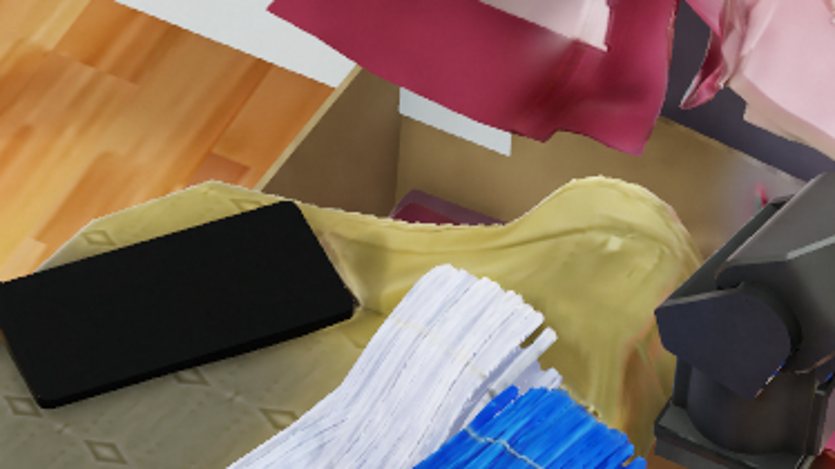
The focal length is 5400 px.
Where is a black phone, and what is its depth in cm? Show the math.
Location: (141, 304)
Opposite edges: (6, 351), (327, 258)
Apparent span = √((327 - 6)² + (351 - 258)²) = 334 px
True span ≈ 15.1 cm
Depth = focal length × true span / apparent span = 5400 × 15.1 / 334 = 244.1 cm
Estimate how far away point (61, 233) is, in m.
2.988
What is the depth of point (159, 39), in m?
3.094
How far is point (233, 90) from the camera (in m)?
3.073
